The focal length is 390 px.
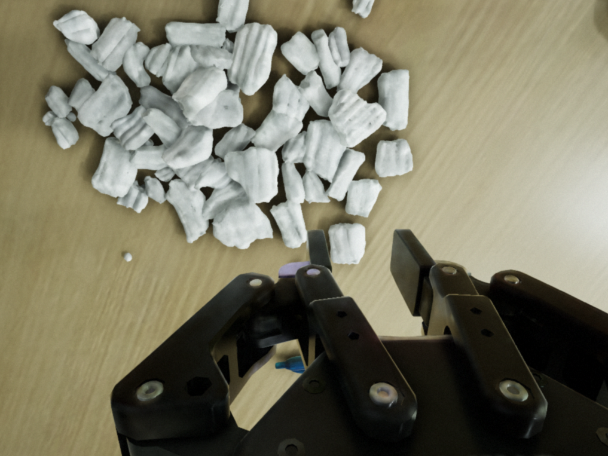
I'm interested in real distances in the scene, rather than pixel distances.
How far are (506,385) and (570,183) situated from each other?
0.767ft

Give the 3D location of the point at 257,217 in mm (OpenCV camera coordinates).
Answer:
(-28, -6, 238)

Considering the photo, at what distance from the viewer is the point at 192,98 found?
0.199 meters

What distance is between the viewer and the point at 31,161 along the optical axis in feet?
0.764

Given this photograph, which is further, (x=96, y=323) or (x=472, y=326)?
(x=96, y=323)

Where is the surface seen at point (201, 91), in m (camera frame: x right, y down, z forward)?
(-0.053, -0.071, 0.201)

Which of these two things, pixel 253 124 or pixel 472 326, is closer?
pixel 472 326

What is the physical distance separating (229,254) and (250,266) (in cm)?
1.6

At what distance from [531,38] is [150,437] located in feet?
0.860

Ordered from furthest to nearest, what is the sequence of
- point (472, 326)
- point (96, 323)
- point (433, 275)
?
point (96, 323) > point (433, 275) > point (472, 326)

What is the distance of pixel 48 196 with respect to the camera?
24.2 centimetres

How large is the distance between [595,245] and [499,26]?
0.170m

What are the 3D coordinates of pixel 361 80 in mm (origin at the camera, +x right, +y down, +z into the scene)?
(32, -83, 219)

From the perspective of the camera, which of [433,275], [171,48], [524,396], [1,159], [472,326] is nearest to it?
[524,396]

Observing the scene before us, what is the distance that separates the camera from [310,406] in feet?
0.264

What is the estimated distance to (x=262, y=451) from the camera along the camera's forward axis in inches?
2.79

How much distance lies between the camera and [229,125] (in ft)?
0.704

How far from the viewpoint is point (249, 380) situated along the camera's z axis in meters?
0.308

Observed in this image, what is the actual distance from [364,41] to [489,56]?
2.89 inches

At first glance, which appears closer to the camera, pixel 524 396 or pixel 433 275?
pixel 524 396

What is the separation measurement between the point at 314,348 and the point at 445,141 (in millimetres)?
181

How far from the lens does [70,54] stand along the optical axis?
0.675ft

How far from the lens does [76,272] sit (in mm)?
263
